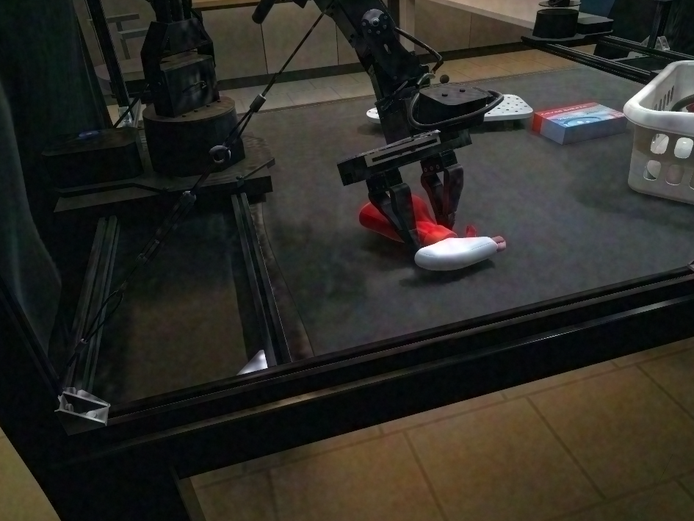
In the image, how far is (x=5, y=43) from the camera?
61.9 cm

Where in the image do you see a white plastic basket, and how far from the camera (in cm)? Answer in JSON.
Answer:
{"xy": [675, 78], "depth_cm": 75.1}

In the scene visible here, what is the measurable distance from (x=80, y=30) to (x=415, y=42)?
0.65m

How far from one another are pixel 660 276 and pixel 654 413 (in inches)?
39.60

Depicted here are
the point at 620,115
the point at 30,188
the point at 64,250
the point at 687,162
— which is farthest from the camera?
the point at 620,115

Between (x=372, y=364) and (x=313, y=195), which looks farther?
(x=313, y=195)

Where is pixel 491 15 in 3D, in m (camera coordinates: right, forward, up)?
(0.591, 2.099, 1.001)

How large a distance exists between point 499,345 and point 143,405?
0.30 meters

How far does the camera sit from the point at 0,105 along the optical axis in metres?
0.45

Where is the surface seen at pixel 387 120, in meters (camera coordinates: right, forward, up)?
(0.041, 0.524, 0.143)

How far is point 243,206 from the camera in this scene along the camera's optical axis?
65.2 cm

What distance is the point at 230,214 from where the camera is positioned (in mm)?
676

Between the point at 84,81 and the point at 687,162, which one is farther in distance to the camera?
the point at 84,81

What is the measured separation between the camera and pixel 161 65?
25.48 inches

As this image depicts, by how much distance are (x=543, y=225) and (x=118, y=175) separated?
54.3 cm

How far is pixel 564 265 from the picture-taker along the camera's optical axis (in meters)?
0.54

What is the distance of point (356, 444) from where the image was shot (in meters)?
1.26

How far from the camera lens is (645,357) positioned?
1447 mm
